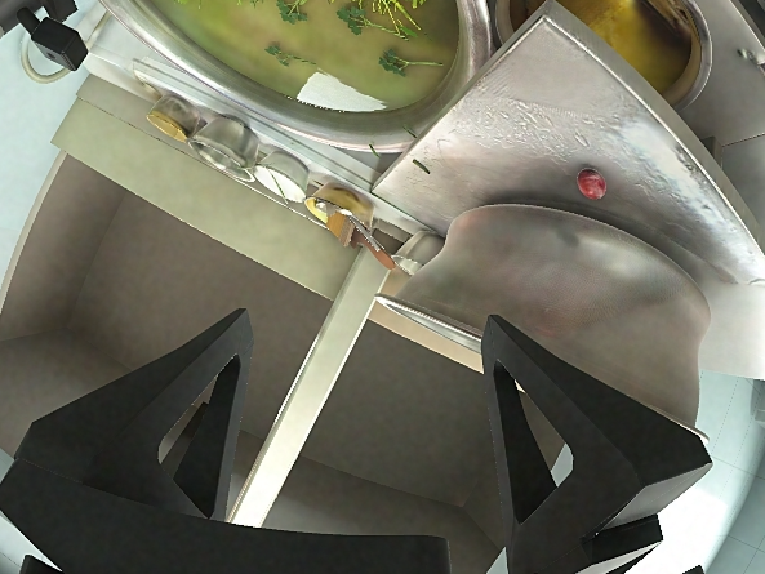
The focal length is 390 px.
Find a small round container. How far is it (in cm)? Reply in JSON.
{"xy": [343, 192], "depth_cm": 81.1}
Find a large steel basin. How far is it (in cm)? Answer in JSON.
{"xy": [333, 89], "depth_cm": 60.0}
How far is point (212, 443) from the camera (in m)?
0.092
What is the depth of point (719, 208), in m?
0.254
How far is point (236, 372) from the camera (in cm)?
10.5
